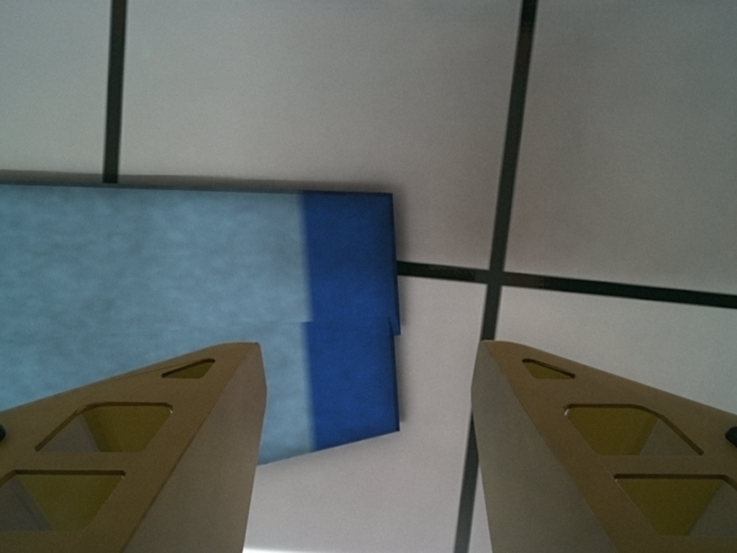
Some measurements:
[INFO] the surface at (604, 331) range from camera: 14 centimeters
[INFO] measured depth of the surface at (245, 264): 14 centimeters
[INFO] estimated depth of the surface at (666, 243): 14 centimeters
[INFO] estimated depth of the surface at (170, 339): 14 centimeters
